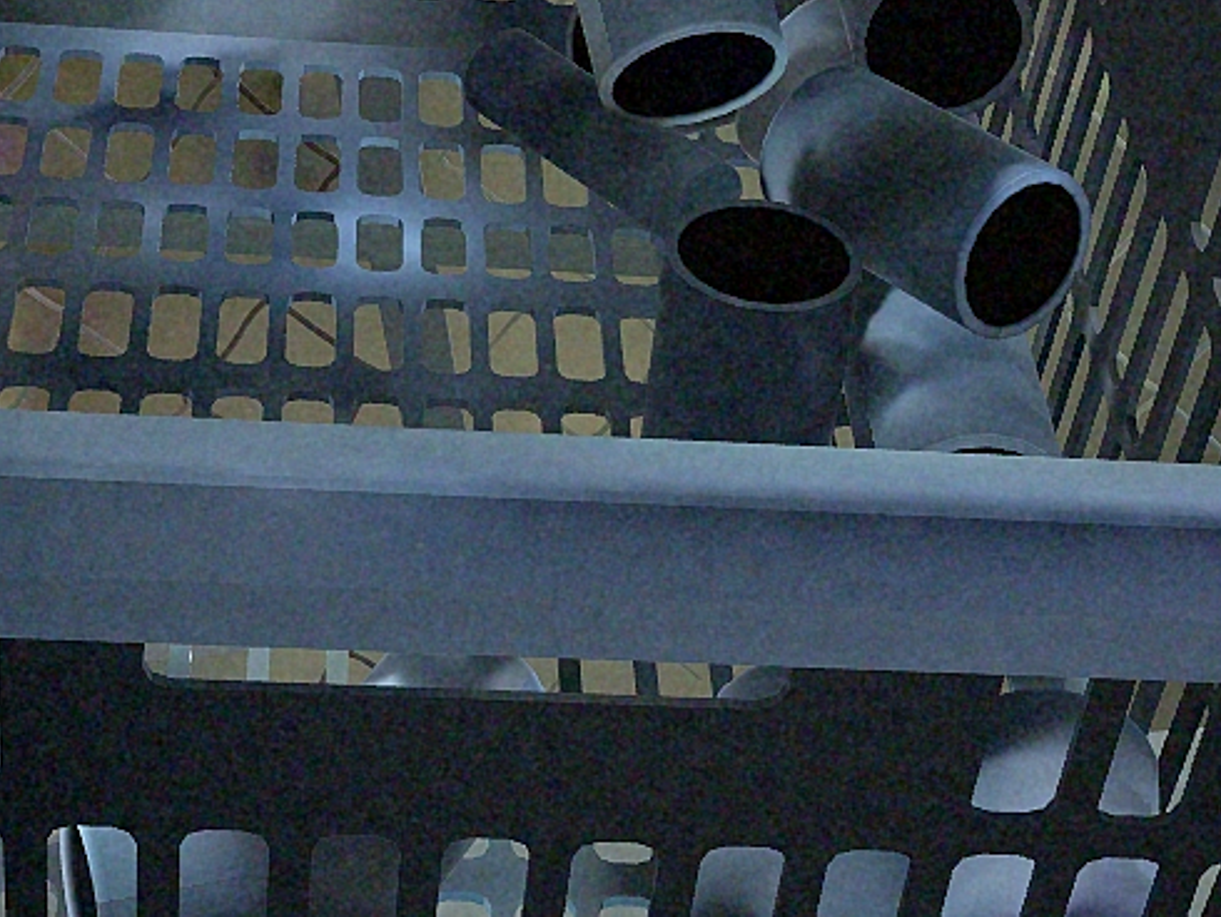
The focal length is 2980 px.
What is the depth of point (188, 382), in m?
0.659
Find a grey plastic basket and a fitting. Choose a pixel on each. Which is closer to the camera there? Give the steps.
Grey plastic basket: at (61, 556), depth ≈ 36.1 cm
Fitting: at (875, 173), depth ≈ 62.4 cm
Depths: 36.1 < 62.4
Answer: grey plastic basket
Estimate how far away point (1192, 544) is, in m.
0.373
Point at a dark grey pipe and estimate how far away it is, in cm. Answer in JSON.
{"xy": [664, 168], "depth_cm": 71.1}
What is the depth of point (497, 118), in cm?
74.9
